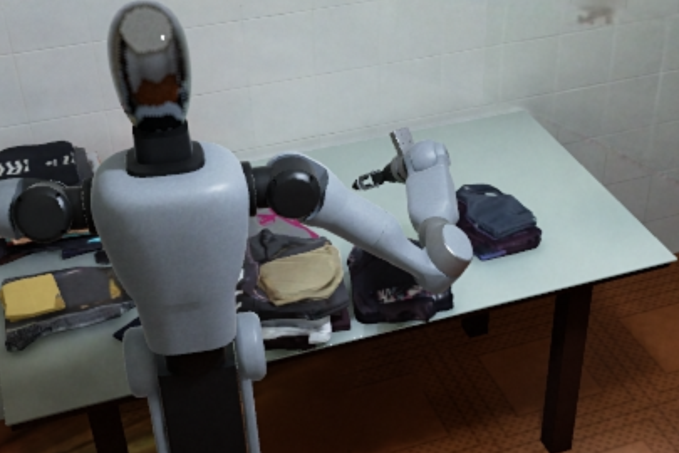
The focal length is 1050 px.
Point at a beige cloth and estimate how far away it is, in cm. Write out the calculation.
Location: (305, 270)
Edge pixels: (260, 290), (343, 267)
Size in pixels = √((343 − 260)² + (290 − 267)²) = 86 px
True size ≈ 20.4 cm
Depth = focal length × true size ÷ size in pixels = 1050 × 20.4 ÷ 86 = 249.1 cm
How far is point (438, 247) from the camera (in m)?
2.059
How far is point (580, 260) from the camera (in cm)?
268.0
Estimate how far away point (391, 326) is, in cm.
246.8
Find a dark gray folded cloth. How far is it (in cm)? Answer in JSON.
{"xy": [89, 284], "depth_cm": 257.3}
